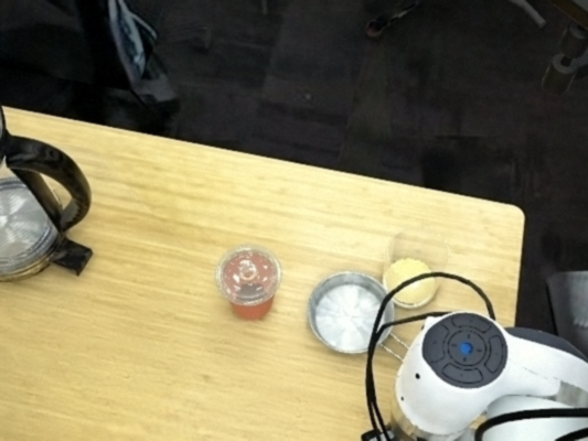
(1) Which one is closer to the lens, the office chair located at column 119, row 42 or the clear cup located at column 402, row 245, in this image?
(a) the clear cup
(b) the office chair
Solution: a
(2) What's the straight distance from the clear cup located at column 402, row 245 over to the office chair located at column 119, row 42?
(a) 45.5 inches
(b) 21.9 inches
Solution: a
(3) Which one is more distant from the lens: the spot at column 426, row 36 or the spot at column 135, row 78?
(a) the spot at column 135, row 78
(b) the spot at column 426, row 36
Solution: b
